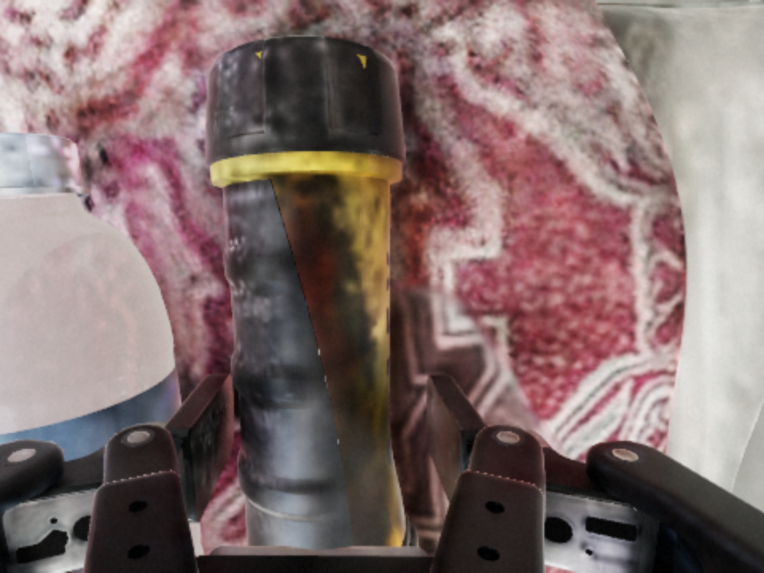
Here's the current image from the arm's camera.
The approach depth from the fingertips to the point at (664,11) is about 0.054 meters.
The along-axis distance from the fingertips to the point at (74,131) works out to 0.008 meters.
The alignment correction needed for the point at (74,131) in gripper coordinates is 0.075 meters left and 0.079 meters up.
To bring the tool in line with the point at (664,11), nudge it right.
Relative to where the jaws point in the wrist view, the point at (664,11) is 0.130 meters up.
